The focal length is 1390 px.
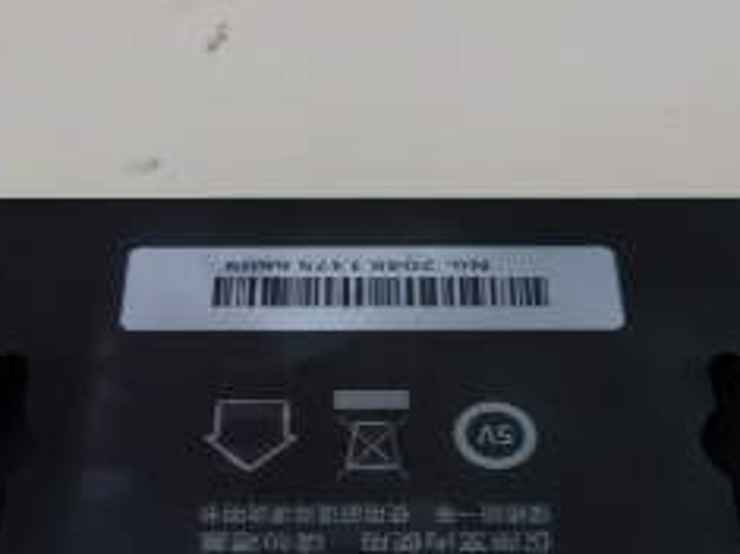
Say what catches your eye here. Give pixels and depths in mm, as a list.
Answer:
- black network box [725,546]: 98 mm

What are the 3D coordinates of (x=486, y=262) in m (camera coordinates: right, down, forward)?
(0.010, -0.001, 0.116)

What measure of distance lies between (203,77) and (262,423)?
0.116 meters

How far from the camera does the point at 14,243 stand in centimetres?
11.8

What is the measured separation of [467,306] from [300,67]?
0.350ft

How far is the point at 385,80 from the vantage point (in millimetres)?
210

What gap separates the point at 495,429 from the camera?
0.105 meters

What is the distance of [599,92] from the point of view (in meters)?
0.206

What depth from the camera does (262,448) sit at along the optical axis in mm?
103

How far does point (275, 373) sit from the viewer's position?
108 millimetres

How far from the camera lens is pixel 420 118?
0.204m

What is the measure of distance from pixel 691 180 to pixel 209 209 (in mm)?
93

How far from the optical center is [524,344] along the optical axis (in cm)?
11.0

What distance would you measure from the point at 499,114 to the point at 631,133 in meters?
0.019

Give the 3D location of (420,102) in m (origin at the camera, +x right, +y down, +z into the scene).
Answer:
(0.007, -0.025, 0.206)
